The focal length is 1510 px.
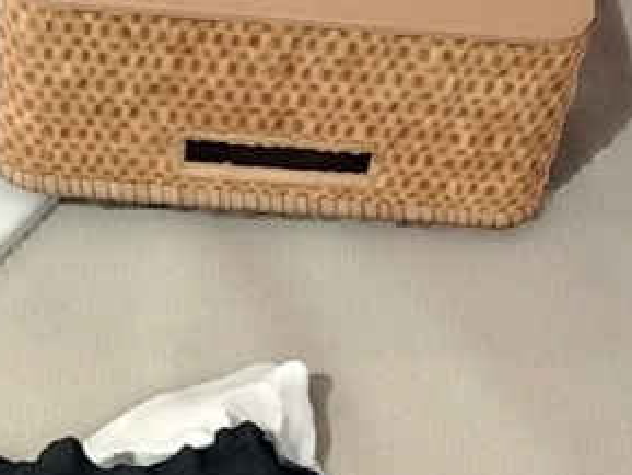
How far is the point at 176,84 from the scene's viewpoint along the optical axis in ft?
2.330

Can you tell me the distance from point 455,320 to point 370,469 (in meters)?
0.098

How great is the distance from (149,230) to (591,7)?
0.243 metres

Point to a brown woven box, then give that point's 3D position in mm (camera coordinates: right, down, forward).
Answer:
(186, 7), at (-58, -102, 677)

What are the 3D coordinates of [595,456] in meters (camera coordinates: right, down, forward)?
(0.132, 0.104, 0.720)

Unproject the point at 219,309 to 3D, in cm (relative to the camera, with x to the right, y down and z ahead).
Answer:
(-4.8, 3.6, 74.9)

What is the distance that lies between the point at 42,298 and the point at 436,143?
0.209m

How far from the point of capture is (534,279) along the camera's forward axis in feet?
2.556

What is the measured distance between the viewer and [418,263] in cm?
77.7

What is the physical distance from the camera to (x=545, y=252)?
790mm

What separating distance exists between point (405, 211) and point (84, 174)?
0.165 metres

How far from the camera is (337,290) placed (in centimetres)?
76.2

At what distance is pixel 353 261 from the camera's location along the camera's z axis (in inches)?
30.49

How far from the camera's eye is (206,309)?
0.749m

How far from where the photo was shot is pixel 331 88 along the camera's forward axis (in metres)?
0.715
